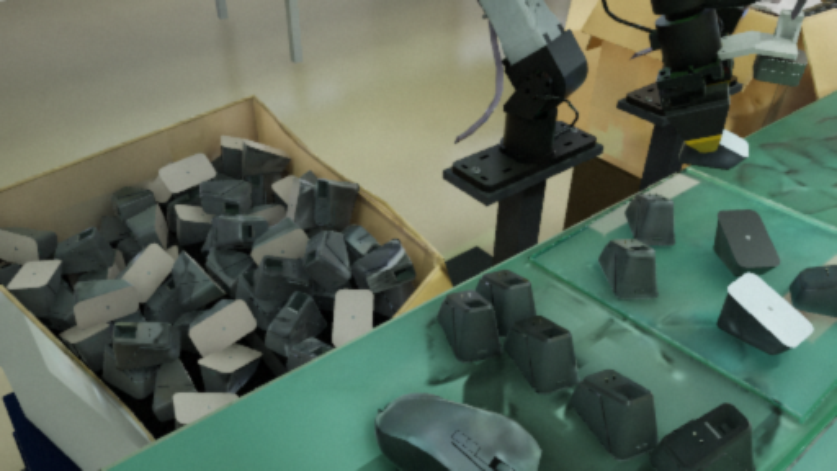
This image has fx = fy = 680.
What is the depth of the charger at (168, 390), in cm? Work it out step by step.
True size: about 4.1 cm
Edges: (153, 399), (189, 379)
Size in the image = sqrt((189 - 153)^2 + (399 - 379)^2) = 41 px
Depth = focal length * true size / size in the image = 680 * 4.1 / 41 = 68.0 cm
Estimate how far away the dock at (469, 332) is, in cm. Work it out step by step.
True size: about 6.4 cm
Edges: (460, 291), (476, 361)
Size in the image = sqrt((476 - 460)^2 + (361 - 291)^2) = 72 px
Depth = focal length * true size / size in the image = 680 * 6.4 / 72 = 60.4 cm
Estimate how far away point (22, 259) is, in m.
0.846
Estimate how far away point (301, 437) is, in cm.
50.2
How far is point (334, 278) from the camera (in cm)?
75.5
